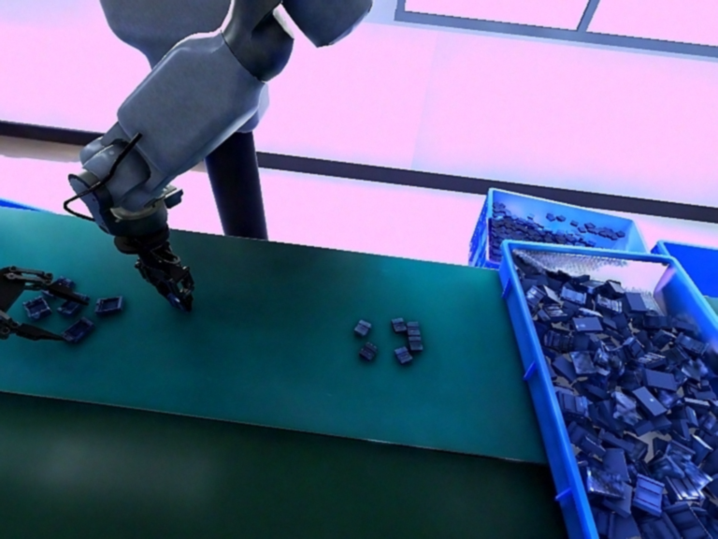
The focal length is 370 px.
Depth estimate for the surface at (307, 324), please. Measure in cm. It's roughly 73.4 centimeters from the lens.
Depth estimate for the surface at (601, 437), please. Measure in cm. It's roughly 58.4 centimeters from the lens.
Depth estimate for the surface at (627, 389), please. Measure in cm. It's roughly 65.3 centimeters from the lens.
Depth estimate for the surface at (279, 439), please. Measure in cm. It's roughly 59.5 centimeters from the lens.
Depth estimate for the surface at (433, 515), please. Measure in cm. It's roughly 54.0 centimeters from the lens.
